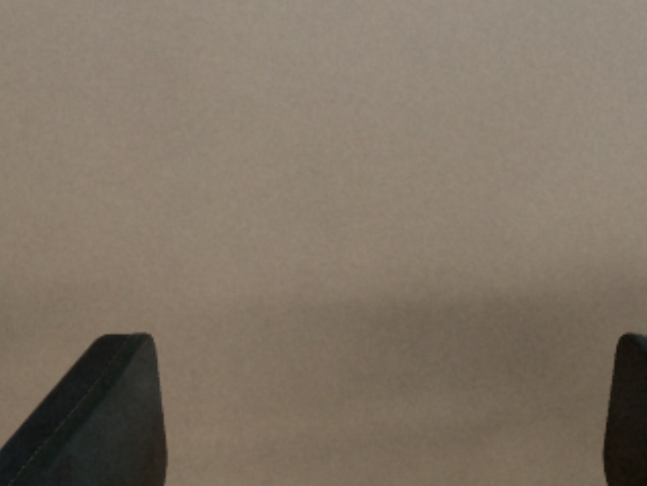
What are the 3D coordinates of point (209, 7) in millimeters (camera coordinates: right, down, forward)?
(-32, -67, 174)

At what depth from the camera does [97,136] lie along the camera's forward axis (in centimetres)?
17.9

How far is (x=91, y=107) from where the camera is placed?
176 millimetres

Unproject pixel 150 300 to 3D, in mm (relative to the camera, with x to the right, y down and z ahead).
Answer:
(-55, 18, 198)

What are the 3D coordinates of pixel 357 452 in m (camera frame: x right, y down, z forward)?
(0.013, 0.079, 0.234)

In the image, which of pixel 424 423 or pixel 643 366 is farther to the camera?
pixel 424 423

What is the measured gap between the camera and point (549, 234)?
0.221 meters

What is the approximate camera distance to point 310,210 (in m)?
0.199

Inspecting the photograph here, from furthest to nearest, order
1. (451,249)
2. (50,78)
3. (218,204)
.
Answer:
(451,249)
(218,204)
(50,78)

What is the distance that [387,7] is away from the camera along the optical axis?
183 mm

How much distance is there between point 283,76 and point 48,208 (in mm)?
79

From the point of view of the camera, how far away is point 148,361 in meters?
0.074

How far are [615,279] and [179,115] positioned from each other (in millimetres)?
174

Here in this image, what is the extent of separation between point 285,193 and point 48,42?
7.8 cm

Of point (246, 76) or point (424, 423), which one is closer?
point (246, 76)

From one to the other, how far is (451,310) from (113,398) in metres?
0.174

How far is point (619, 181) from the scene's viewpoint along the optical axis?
0.723 feet

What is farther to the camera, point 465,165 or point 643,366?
point 465,165

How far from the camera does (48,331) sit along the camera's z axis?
0.194m

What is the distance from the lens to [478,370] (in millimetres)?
234

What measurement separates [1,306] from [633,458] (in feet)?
0.584

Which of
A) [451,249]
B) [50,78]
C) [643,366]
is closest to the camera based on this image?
[643,366]
